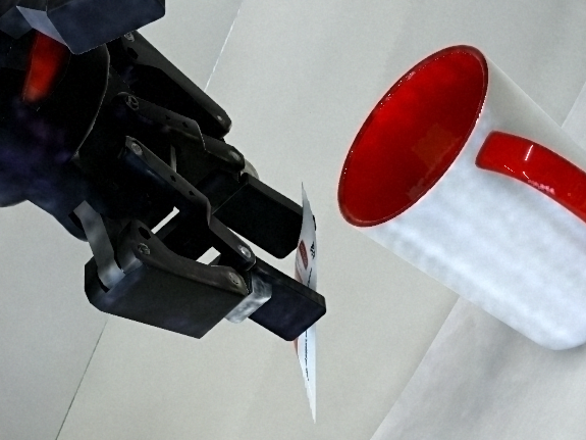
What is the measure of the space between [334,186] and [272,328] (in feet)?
1.385

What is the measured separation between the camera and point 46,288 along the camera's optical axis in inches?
70.10

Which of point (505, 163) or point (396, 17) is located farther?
point (396, 17)

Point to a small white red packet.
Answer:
(306, 239)

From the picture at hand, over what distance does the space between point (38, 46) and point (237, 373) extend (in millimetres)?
496

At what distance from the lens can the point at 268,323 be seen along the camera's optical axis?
4.149 ft

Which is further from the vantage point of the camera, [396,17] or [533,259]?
[396,17]

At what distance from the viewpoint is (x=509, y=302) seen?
1.403 meters

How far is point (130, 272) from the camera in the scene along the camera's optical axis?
1.186 meters

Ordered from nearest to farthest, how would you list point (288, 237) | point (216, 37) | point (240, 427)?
point (288, 237) < point (240, 427) < point (216, 37)

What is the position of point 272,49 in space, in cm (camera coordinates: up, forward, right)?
(9.2, 182.7, -1.1)

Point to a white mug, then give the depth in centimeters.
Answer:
(526,247), 138.2 centimeters

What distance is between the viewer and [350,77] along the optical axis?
68.39 inches

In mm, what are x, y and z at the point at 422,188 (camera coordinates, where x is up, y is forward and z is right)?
(13, 1443, 55)

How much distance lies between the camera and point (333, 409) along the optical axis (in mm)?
1563

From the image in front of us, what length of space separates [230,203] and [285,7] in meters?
0.568

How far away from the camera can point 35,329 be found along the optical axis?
5.814ft

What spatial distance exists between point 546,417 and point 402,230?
108mm

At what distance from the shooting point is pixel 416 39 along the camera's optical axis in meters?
1.703
